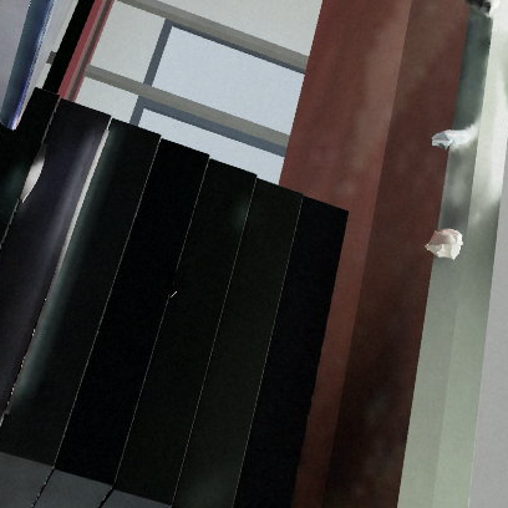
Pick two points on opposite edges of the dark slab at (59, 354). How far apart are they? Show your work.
Actual size ≈ 3.0 cm
Opposite edges: (33, 345), (86, 365)
Apparent size = √((86 - 33)² + (365 - 345)²) = 57 px
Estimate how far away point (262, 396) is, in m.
0.676
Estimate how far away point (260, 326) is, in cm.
69.5
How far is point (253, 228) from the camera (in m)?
0.728
